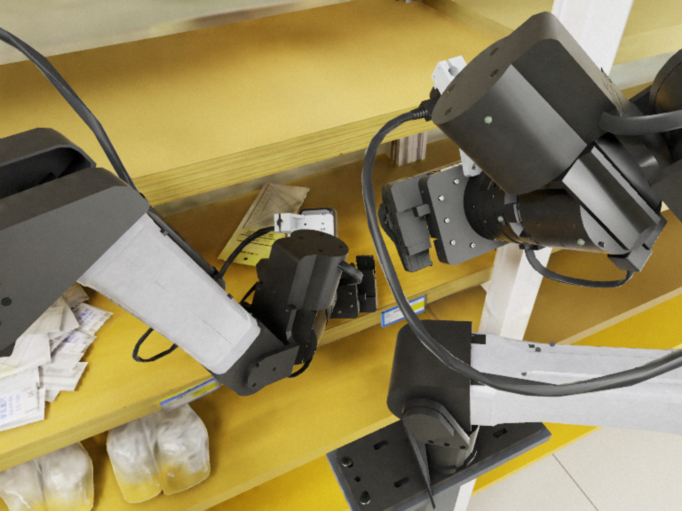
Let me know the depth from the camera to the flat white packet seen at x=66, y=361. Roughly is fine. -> about 60 cm
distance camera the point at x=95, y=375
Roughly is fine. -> about 60 cm
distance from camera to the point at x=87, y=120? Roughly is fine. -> about 30 cm
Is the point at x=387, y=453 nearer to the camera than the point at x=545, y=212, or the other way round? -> the point at x=545, y=212
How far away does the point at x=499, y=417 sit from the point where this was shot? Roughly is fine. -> about 41 cm
